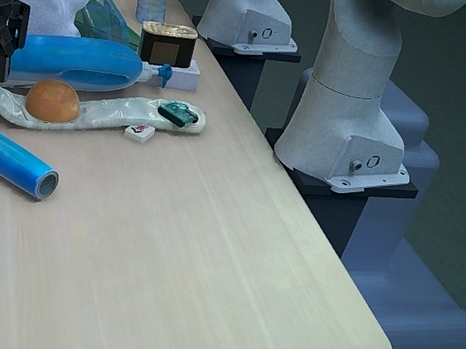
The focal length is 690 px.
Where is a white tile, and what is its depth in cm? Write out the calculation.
Pixel: (144, 134)
Opposite edges: (124, 134), (153, 134)
Size in pixels = 153 - 124 = 29 px
True size: about 4.7 cm
Depth = focal length * true size / size in pixels = 690 * 4.7 / 29 = 111.8 cm
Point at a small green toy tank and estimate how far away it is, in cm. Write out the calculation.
Pixel: (174, 108)
Opposite edges: (164, 103), (193, 123)
Size in pixels = sqrt((193 - 164)^2 + (123 - 103)^2) = 35 px
True size: about 5.6 cm
Depth = focal length * true size / size in pixels = 690 * 5.6 / 35 = 110.4 cm
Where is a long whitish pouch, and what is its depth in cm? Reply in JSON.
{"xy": [14, 102], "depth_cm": 103.4}
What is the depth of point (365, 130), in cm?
103.2
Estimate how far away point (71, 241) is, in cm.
83.7
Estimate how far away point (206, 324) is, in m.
0.767
